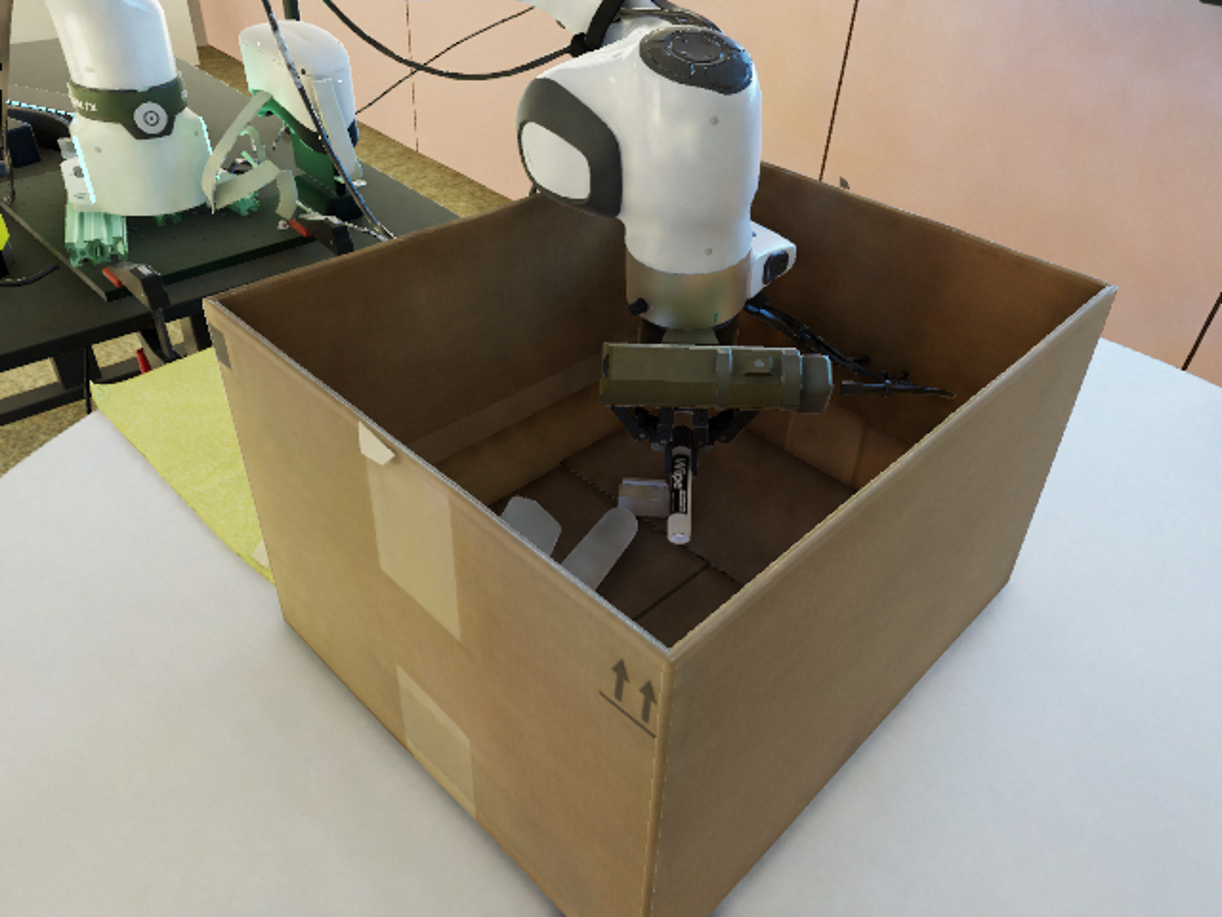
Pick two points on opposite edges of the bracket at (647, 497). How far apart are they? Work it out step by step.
Actual span ≈ 4.2 cm
Opposite edges: (618, 497), (667, 497)
Apparent span = 667 - 618 = 49 px
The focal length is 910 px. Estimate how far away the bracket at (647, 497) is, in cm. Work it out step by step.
Distance from the camera = focal length · actual span / apparent span = 910 · 4.2 / 49 = 78.0 cm
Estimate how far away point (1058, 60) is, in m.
1.74
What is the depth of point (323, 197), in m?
1.18
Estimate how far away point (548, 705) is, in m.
0.42
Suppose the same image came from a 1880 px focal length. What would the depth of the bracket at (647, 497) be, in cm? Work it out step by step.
Distance from the camera = focal length · actual span / apparent span = 1880 · 4.2 / 49 = 161.1 cm
